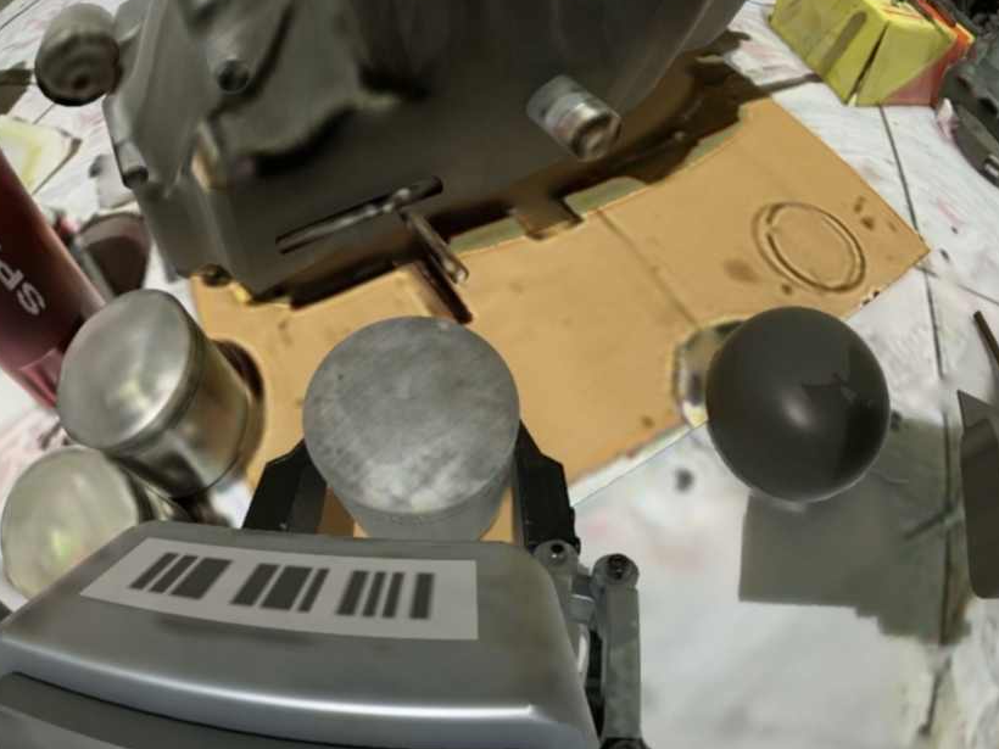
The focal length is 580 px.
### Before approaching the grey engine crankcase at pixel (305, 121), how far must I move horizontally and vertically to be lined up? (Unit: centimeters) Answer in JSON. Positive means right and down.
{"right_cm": -3.3, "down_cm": -8.7}

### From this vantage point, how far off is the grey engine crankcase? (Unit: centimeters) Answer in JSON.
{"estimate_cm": 15.4}

